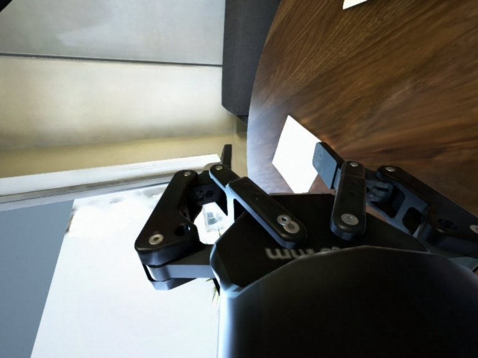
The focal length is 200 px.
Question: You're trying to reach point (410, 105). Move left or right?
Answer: Right, that's it.

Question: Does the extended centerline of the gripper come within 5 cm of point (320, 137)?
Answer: No

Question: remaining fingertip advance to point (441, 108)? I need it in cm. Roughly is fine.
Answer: Estimated 3 cm.

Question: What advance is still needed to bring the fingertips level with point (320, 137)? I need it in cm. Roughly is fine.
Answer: Approx. 15 cm.

